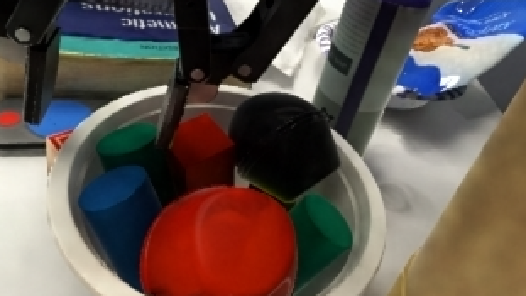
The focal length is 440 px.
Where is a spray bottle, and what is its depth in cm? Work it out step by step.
Position in the image: (366, 14)
Opposite edges: (331, 43), (400, 74)
Size in the image = √((400 − 331)² + (74 − 43)²) = 76 px
Real size ≈ 4.9 cm
Depth = focal length × real size / size in the image = 440 × 4.9 / 76 = 28.4 cm
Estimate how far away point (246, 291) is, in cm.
15.0
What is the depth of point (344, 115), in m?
0.295
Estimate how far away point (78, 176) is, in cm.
20.0
